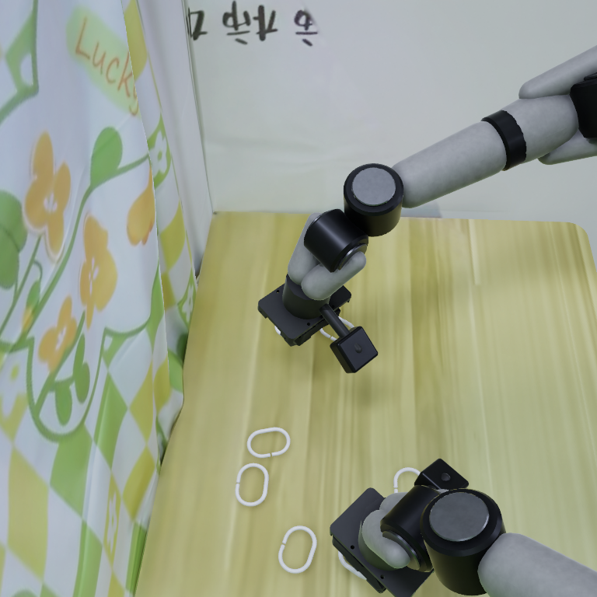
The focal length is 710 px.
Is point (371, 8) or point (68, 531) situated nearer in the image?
point (68, 531)

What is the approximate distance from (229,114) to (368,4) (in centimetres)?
26.0

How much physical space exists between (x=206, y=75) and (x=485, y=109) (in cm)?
39.1

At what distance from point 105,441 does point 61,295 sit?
0.203 m

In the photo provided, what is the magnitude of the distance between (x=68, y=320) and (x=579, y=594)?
1.361 ft

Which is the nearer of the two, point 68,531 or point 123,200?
point 68,531

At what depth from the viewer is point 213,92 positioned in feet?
3.309

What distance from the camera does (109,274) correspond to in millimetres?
647

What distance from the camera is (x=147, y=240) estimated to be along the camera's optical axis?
695mm

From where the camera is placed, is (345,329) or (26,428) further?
(345,329)

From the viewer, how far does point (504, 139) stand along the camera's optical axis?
0.757m

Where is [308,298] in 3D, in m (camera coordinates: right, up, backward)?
(0.011, 0.000, -0.808)

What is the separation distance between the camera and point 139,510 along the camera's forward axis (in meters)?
0.812

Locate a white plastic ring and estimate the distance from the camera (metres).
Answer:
(251, 436), 0.901 metres

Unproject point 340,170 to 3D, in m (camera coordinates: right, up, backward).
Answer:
(0.067, 0.201, -1.111)

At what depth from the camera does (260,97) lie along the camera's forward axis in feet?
3.342

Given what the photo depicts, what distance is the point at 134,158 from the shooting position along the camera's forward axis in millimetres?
621

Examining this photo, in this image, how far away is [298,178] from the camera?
1.135 meters
